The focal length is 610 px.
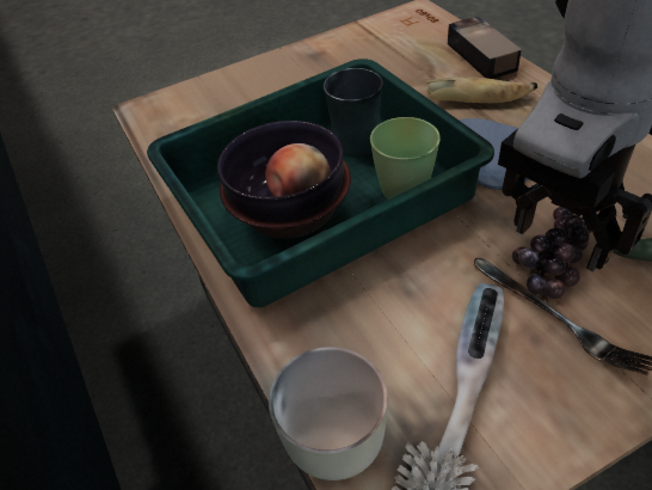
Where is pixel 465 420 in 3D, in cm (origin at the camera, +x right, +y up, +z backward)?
(12.1, -15.2, -54.0)

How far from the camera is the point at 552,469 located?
0.520m

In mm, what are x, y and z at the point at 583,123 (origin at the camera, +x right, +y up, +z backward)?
(206, 97, -493)

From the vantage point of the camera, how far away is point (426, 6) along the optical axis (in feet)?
3.602

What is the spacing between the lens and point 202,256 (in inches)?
28.23

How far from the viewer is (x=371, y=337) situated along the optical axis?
622 millimetres

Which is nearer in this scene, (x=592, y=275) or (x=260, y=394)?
(x=592, y=275)

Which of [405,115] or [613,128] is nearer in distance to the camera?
[613,128]

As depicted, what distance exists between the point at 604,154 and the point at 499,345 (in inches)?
8.23

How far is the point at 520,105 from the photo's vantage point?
34.31 inches

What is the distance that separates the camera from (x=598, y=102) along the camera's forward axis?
486mm

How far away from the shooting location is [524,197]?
642mm

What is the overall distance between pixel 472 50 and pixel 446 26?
13.4 centimetres

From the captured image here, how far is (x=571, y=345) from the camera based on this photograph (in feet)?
1.964

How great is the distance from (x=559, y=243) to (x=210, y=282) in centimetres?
38.0

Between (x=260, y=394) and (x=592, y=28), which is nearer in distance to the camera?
(x=592, y=28)

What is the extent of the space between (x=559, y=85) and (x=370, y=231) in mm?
244
